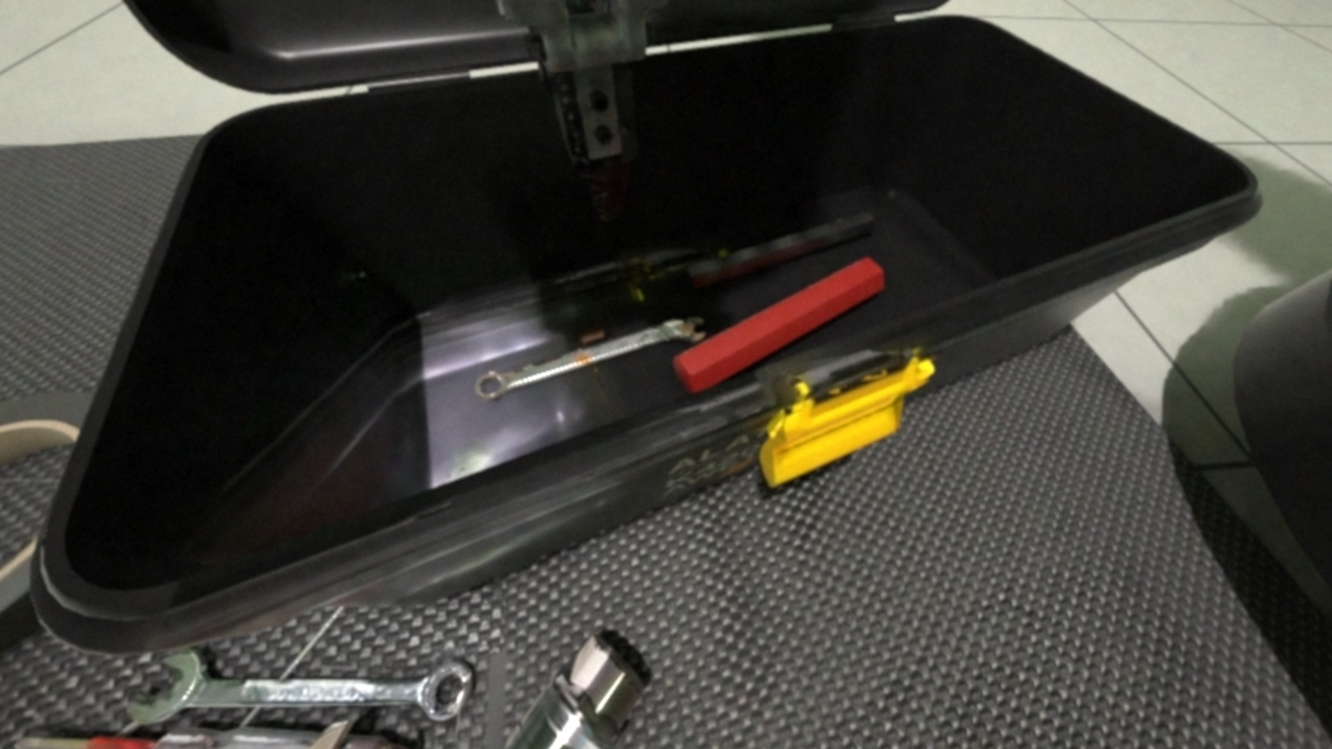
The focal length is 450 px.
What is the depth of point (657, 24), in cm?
24.6
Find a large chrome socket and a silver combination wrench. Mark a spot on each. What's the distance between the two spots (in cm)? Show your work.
Large chrome socket: pixel (583, 713), depth ≈ 14.4 cm
Silver combination wrench: pixel (189, 682), depth ≈ 16.0 cm
Gap in the image plane ≈ 14.6 cm
Depth gap = 16.0 − 14.4 = 1.6 cm
Straight-line distance = √(gap in the image plane² + depth gap²) = √(14.6² + 1.6²) = 14.7 cm
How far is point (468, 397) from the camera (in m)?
0.233
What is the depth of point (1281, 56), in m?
0.586
